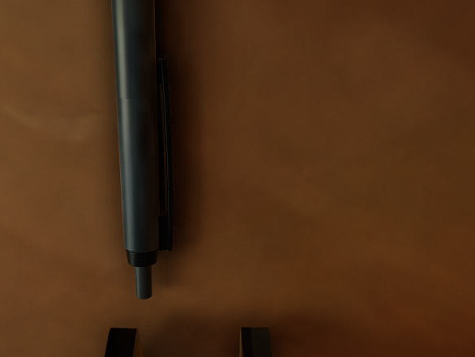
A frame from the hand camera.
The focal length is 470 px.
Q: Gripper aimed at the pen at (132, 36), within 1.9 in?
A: no
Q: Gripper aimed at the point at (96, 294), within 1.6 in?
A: yes
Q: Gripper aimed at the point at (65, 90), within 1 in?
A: no
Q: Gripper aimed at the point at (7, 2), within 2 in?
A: no
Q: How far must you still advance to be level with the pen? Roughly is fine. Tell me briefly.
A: 1 in or so.
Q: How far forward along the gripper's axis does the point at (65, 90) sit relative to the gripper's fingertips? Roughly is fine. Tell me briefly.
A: Something like 1 in.
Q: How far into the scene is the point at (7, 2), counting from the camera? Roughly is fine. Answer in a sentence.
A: That's 4 in.
